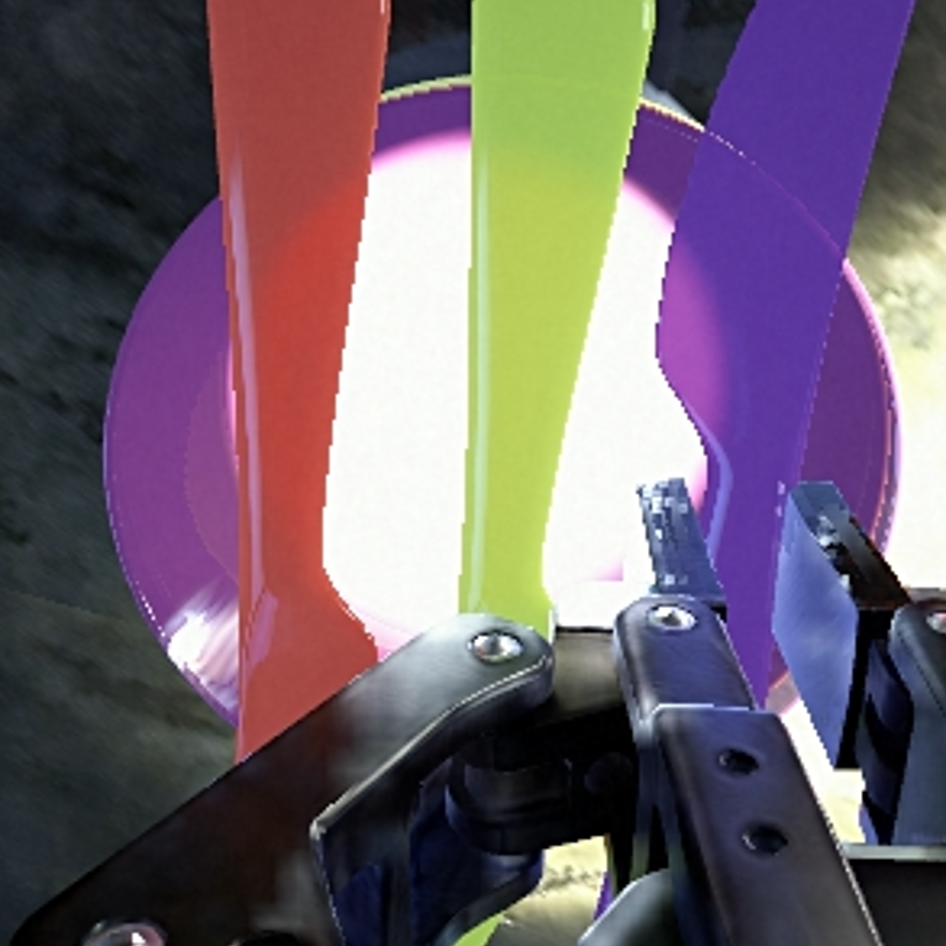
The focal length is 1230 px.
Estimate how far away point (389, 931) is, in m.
0.107
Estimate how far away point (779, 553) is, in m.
0.166
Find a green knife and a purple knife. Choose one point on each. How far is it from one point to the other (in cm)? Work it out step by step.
Green knife: at (573, 11), depth ≈ 15.0 cm
Purple knife: at (808, 133), depth ≈ 14.7 cm
Difference across the image ≈ 3.2 cm
Depth difference = 15.0 - 14.7 = 0.3 cm
Distance = sqrt(difference across the image^2 + depth difference^2) = sqrt(3.2^2 + 0.3^2) = 3.2 cm
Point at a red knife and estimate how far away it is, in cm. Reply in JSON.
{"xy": [295, 185], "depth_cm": 15.9}
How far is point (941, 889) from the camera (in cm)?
9.3
